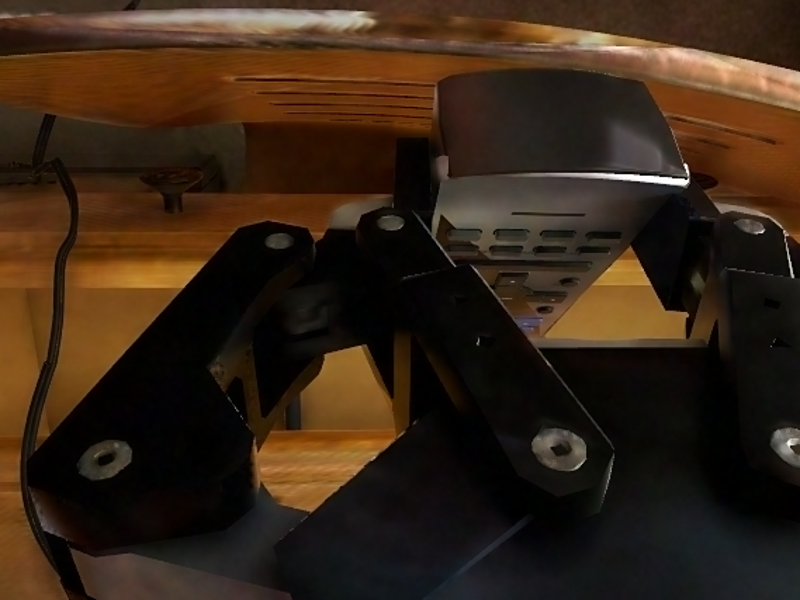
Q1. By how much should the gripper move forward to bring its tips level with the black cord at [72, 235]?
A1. 0.111 m

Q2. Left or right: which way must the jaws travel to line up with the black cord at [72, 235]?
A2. Left

